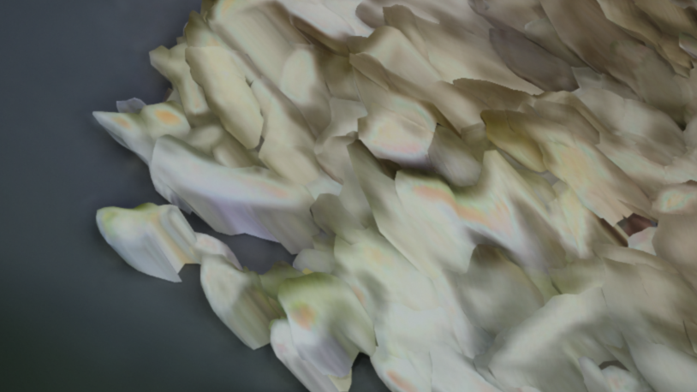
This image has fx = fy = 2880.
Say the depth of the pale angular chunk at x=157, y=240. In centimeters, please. 94.0 centimeters
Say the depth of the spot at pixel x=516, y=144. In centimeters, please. 95.9 centimeters
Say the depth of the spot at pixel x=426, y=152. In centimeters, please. 96.4 centimeters
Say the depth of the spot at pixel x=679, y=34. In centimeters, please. 101.0 centimeters
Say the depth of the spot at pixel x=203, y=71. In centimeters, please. 98.9 centimeters
